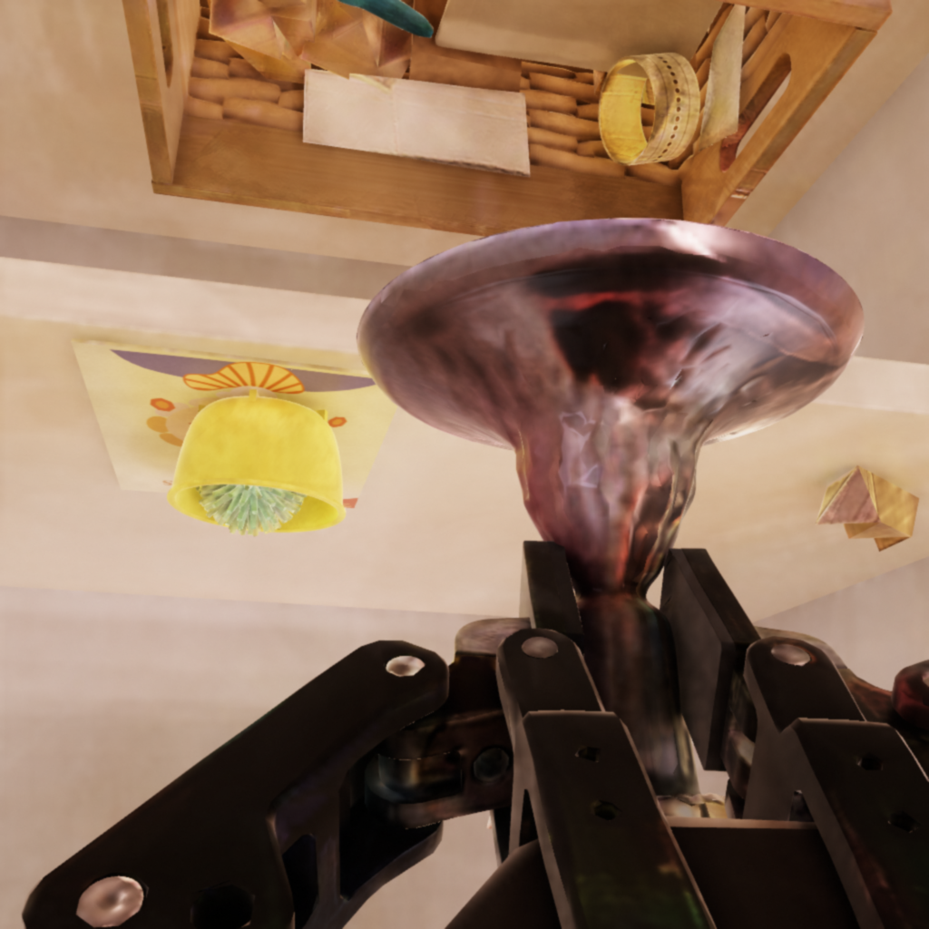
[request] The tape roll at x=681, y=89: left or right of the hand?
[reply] Looks like right.
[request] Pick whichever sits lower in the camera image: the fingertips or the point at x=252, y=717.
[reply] In the camera image, the point at x=252, y=717 appears lower than the fingertips.
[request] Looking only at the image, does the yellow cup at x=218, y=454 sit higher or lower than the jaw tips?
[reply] The yellow cup at x=218, y=454 is higher in the image.
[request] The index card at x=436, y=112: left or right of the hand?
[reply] Looks like left.
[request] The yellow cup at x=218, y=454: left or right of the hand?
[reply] Looks like left.
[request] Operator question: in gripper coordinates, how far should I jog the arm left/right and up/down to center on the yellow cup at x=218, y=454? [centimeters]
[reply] Move 10.6cm left and 1.4cm down.
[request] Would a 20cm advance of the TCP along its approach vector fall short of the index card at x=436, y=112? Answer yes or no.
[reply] Yes.
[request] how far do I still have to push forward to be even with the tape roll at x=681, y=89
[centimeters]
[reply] Roughly 34.7cm.
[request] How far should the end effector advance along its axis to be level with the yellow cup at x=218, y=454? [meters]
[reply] 0.129m more.
